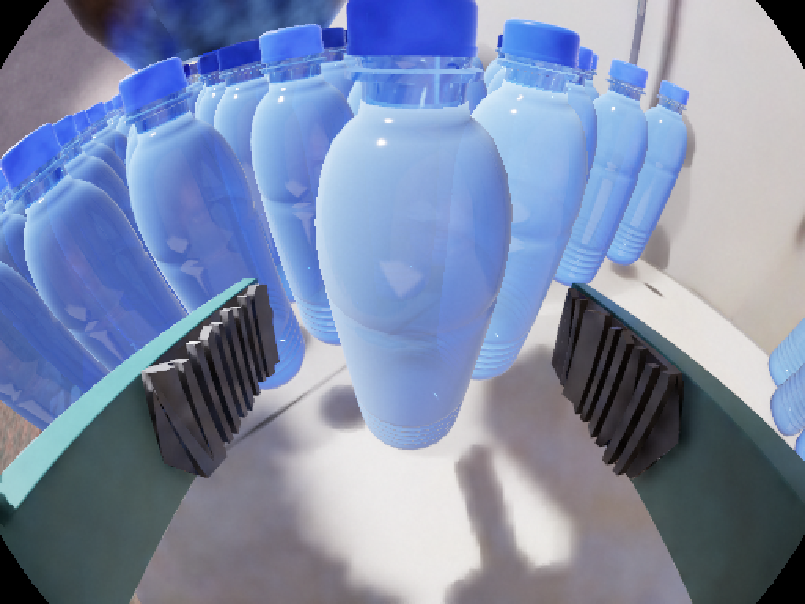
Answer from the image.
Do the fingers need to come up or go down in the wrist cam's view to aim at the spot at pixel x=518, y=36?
up
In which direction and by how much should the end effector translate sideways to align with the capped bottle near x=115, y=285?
left: 121 mm
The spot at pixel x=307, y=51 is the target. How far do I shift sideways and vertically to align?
left: 44 mm; up: 94 mm
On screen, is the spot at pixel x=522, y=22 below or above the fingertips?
above
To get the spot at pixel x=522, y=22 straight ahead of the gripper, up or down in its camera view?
up
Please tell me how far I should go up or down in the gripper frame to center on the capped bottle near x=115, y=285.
up: 7 mm
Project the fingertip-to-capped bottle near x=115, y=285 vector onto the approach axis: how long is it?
15 mm
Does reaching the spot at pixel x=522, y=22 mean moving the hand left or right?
right
